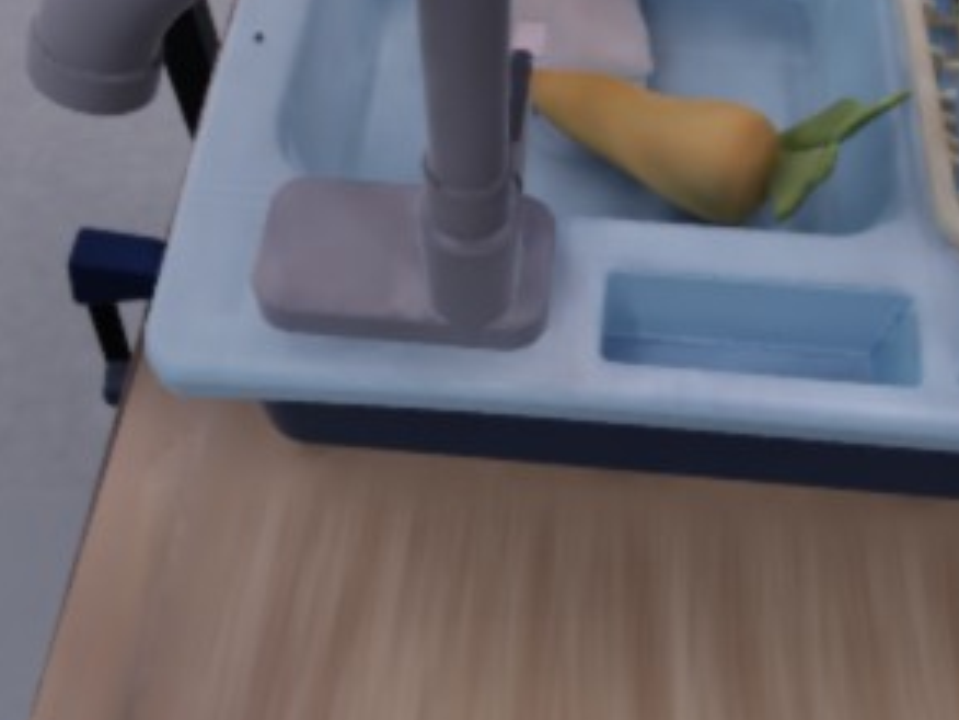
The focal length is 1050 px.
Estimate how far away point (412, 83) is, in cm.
42.9
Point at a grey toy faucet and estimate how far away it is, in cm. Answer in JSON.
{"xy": [346, 281], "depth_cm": 29.8}
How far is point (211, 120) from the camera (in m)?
0.343
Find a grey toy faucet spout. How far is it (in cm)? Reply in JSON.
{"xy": [129, 11], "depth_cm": 16.5}
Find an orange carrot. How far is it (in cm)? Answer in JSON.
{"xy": [730, 159], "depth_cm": 36.4}
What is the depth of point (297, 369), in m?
0.297
